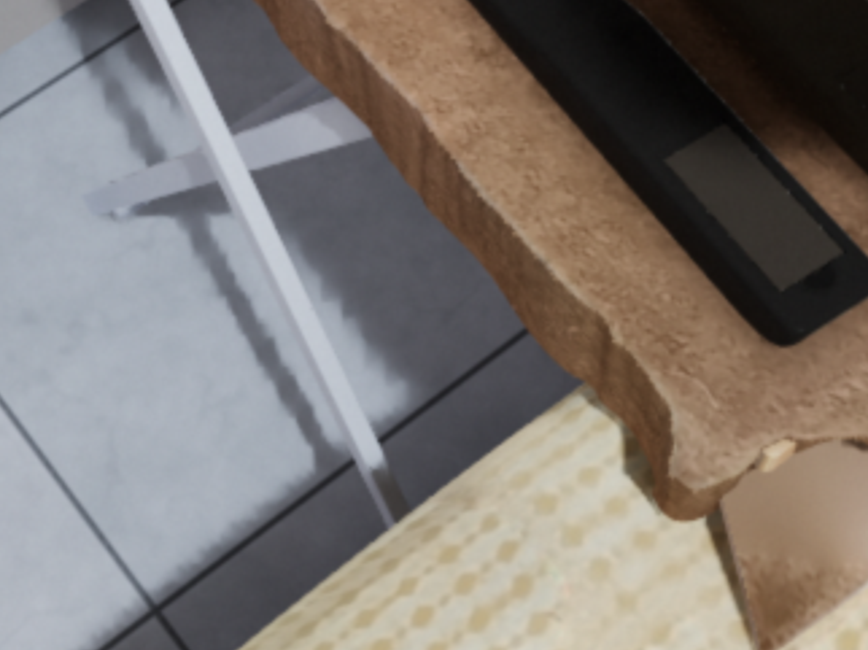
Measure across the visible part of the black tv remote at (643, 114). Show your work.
Physical span: about 4.7 cm
Opposite edges: (601, 154), (692, 70)
Apparent span = sqrt((692 - 601)^2 + (154 - 70)^2) = 124 px
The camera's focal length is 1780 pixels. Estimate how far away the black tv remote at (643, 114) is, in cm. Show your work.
Depth = focal length * physical span / apparent span = 1780 * 4.7 / 124 = 67.5 cm
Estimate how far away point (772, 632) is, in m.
0.644
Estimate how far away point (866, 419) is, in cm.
62.1
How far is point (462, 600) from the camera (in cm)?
67.6
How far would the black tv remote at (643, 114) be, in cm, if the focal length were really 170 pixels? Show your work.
Depth = focal length * physical span / apparent span = 170 * 4.7 / 124 = 6.4 cm
